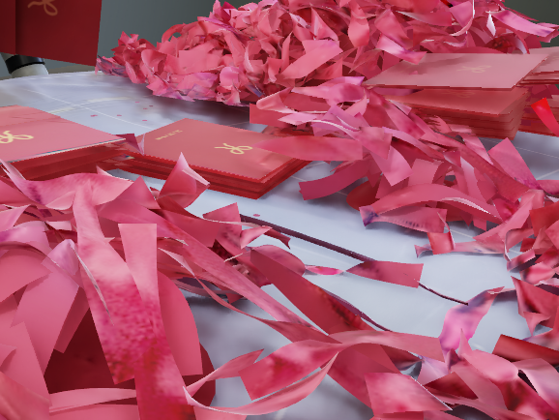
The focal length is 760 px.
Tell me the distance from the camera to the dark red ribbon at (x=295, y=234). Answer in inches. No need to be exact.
22 inches
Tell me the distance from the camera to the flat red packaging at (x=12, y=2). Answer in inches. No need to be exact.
29 inches
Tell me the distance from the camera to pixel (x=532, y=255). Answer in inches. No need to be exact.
21 inches
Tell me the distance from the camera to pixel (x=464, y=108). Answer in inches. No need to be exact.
27 inches
